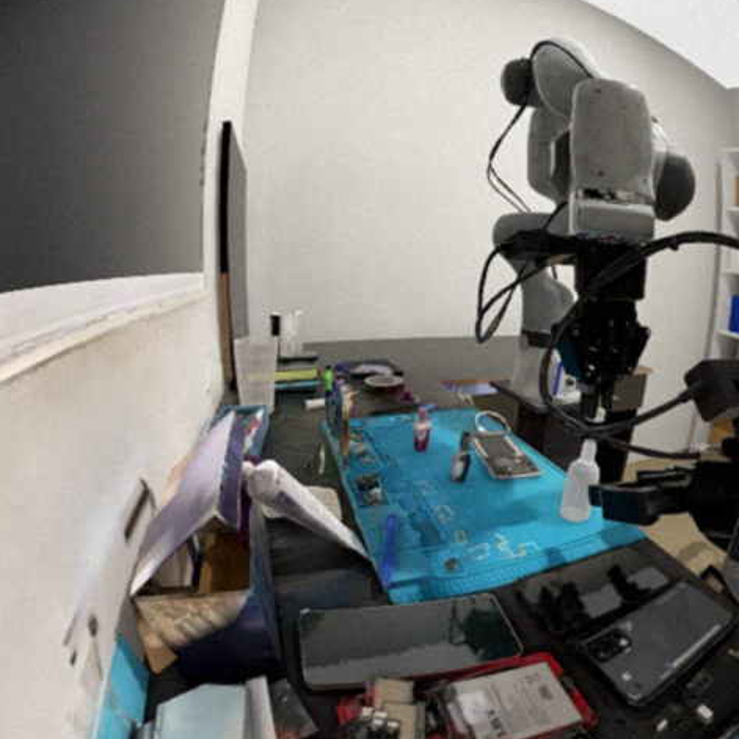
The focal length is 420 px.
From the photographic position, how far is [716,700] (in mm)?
151

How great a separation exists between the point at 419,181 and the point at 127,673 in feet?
5.295

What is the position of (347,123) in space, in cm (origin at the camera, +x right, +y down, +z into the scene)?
(-10.1, -91.5, 136.5)

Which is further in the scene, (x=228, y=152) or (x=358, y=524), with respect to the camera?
(x=228, y=152)

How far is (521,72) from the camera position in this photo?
588mm

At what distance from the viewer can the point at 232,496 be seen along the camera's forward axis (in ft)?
0.779

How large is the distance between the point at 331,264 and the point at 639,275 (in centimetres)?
126.1

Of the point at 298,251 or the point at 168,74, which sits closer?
the point at 168,74

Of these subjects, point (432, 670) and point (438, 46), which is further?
point (438, 46)

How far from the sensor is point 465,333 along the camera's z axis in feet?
5.455

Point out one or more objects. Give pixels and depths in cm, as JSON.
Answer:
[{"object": "black phone midframe", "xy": [736, 677], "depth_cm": 16.1}, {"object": "translucent dropper bottle", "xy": [576, 476], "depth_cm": 39.8}, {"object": "dark blue cardboard box", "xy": [247, 625], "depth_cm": 22.4}, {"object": "red open phone", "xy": [482, 727], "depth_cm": 18.2}]

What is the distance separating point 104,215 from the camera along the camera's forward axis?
27.5 centimetres

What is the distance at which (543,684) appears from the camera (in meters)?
0.206

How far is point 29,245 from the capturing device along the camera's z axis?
0.171 metres

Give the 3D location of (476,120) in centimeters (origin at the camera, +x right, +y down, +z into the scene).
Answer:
(40.3, -102.6, 145.1)

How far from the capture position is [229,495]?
0.772 feet

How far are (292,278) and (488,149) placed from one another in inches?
37.02

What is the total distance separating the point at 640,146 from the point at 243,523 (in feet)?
1.663
